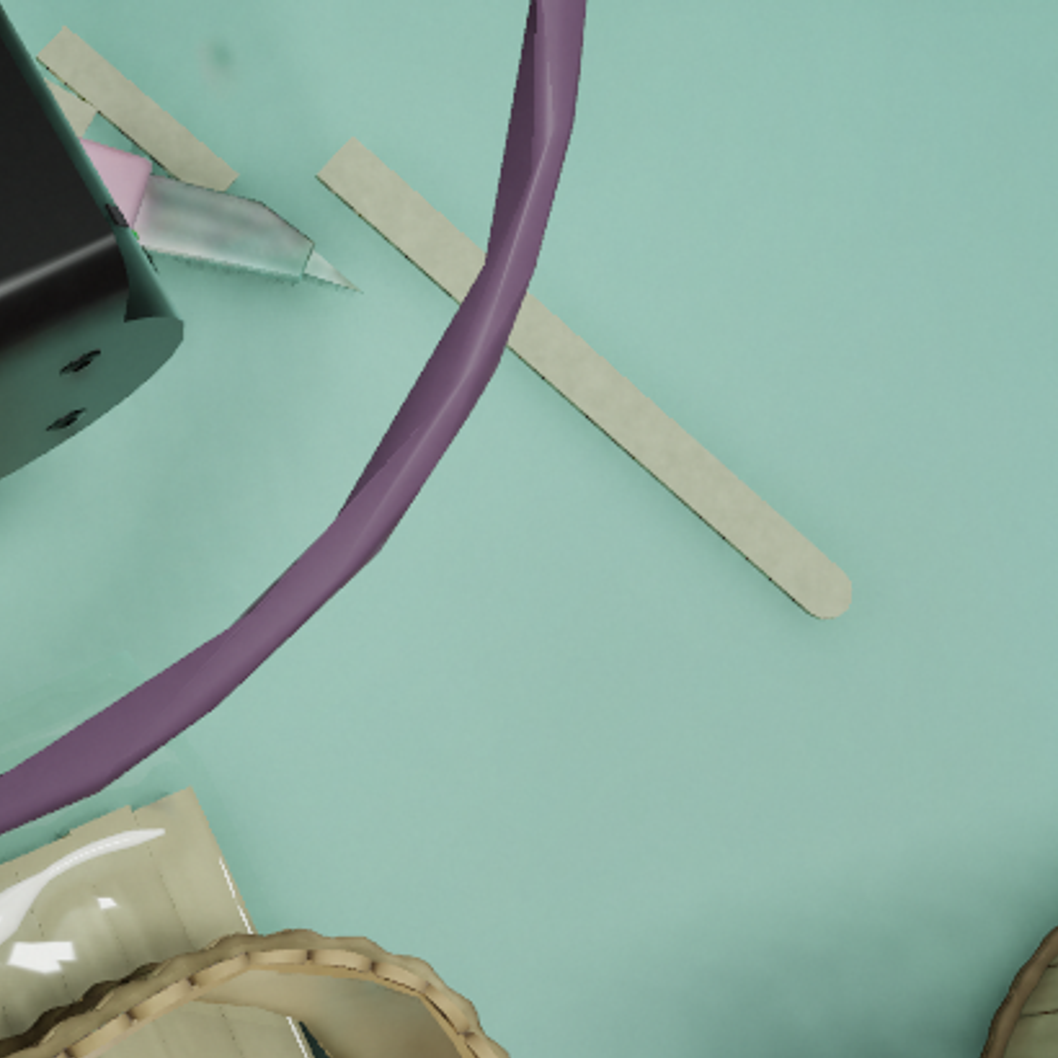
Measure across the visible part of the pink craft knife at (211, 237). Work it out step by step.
Real size ≈ 1.3 cm
Edges: (202, 263), (228, 193)
Apparent size = √((228 - 202)² + (263 - 193)²) = 75 px
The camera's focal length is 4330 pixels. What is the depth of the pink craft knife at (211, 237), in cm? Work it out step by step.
Distance from the camera = focal length × real size / apparent size = 4330 × 1.3 / 75 = 75.1 cm
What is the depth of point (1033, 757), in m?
0.76
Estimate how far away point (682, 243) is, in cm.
76.0
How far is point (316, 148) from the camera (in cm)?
74.6
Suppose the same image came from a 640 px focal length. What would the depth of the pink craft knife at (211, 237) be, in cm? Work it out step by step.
Distance from the camera = focal length × real size / apparent size = 640 × 1.3 / 75 = 11.1 cm
